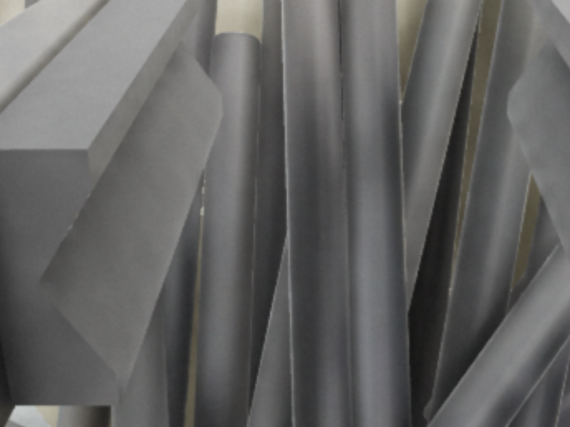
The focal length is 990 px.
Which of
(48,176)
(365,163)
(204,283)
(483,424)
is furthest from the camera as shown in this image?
(204,283)

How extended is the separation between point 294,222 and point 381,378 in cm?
3.3

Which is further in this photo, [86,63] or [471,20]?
[471,20]

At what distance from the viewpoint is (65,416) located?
0.20 meters

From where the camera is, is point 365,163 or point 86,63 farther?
point 365,163

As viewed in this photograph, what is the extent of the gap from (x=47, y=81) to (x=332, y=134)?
117mm

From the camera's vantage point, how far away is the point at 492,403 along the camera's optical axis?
165 millimetres

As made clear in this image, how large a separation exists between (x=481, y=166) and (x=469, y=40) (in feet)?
0.10

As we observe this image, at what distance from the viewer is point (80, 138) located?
6.3cm

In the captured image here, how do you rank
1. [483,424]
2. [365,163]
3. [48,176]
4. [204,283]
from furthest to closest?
[204,283] > [365,163] > [483,424] > [48,176]

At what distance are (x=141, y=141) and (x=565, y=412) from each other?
12.1 centimetres

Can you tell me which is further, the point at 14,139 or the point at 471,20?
the point at 471,20

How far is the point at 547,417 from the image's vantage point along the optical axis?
0.17m

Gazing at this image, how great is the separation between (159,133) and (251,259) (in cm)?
11.0

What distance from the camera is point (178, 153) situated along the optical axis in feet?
0.33

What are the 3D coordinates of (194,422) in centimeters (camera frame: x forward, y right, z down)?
(20.2, -1.8, 4.3)

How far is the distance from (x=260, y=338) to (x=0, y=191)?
0.14 metres

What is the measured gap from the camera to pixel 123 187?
8.5cm

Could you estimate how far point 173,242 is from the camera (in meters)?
0.09

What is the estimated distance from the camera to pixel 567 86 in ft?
0.34

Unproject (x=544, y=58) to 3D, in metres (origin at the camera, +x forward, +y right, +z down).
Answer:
(0.116, 0.031, -0.018)

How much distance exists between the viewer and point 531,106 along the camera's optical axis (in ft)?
0.37

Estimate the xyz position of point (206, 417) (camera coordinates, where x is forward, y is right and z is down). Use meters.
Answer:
(0.200, -0.016, 0.041)
